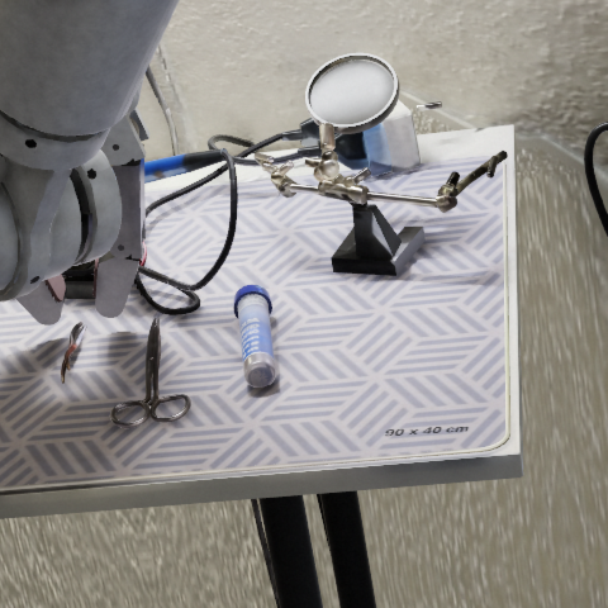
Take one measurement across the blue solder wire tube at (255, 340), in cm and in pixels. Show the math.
Actual size ~ 2.3 cm
Endpoints: (240, 342), (272, 339)
Apparent size = sqrt((272 - 240)**2 + (342 - 339)**2) = 32 px
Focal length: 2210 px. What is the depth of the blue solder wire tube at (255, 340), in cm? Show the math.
Depth = focal length * actual size / apparent size = 2210 * 2.3 / 32 = 158.8 cm
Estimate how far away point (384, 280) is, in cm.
163.4
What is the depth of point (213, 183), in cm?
183.7
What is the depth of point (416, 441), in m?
1.435
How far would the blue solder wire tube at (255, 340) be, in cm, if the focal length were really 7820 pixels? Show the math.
Depth = focal length * actual size / apparent size = 7820 * 2.3 / 32 = 562.1 cm
